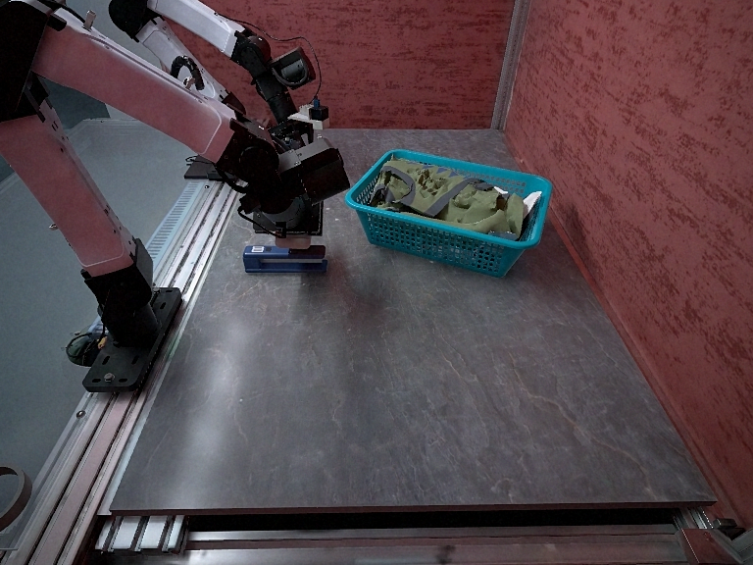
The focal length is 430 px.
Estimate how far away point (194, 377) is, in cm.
61.9
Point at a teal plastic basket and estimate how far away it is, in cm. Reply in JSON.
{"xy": [527, 242], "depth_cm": 69.7}
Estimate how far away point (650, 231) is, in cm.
65.2
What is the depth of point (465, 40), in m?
1.221
